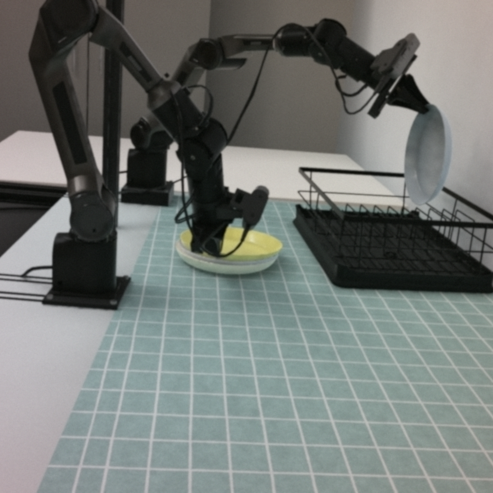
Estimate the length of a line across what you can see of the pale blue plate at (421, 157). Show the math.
Physical size: about 18.5 cm
Edge pixels: (422, 204), (434, 105)
Size in the image = sqrt((434 - 422)^2 + (204 - 105)^2) = 100 px
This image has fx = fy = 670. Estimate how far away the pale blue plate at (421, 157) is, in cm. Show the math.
Distance from the camera = focal length * physical size / size in the image = 670 * 18.5 / 100 = 124.0 cm
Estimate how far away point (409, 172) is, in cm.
134.6
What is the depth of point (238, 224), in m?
1.490
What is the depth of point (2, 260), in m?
1.153
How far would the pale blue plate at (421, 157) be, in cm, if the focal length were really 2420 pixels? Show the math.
Distance from the camera = focal length * physical size / size in the image = 2420 * 18.5 / 100 = 447.7 cm
